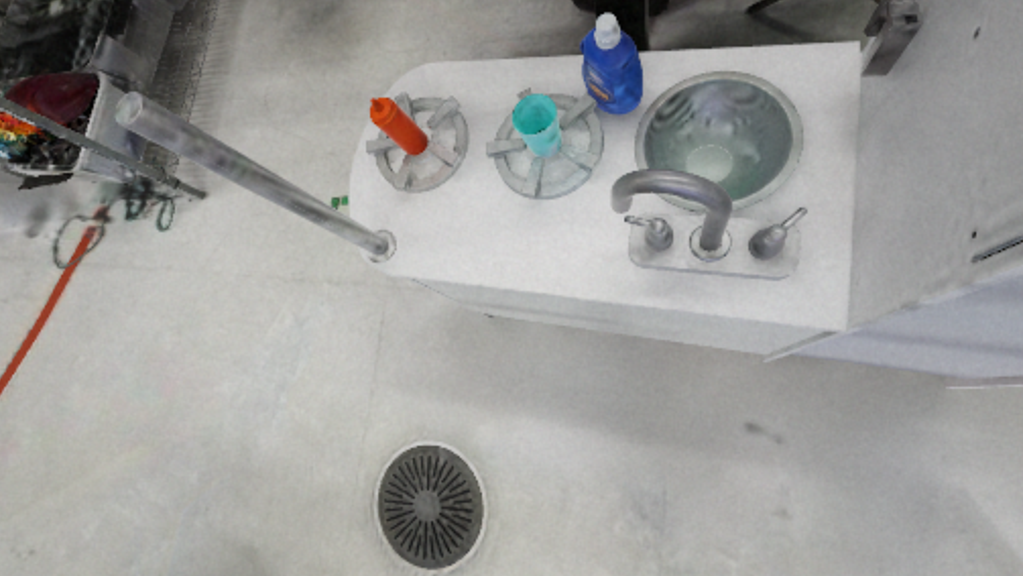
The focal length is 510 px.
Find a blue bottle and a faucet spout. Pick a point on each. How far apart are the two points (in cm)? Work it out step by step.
Blue bottle: at (607, 68), depth ≈ 52.4 cm
Faucet spout: at (686, 184), depth ≈ 39.7 cm
Gap in the image plane ≈ 14.3 cm
Depth gap = 52.4 − 39.7 = 12.7 cm
Total distance = √(gap in the image plane² + depth gap²) = √(14.3² + 12.7²) = 19.1 cm
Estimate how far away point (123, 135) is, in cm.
130.1
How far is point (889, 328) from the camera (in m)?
0.497
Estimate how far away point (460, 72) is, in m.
0.691
